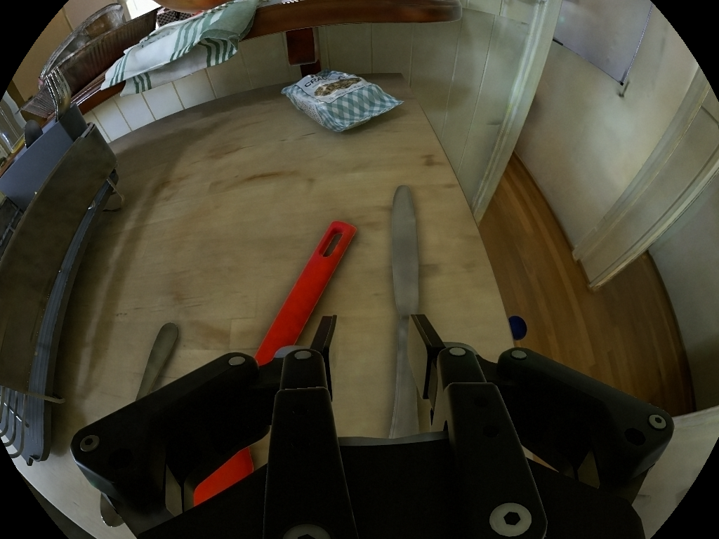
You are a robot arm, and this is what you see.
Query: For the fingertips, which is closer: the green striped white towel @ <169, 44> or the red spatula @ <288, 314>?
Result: the red spatula
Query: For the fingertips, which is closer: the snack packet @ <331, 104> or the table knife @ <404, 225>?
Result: the table knife
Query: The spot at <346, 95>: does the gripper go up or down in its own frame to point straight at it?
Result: up
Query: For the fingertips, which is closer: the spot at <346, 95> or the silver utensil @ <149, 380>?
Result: the silver utensil @ <149, 380>
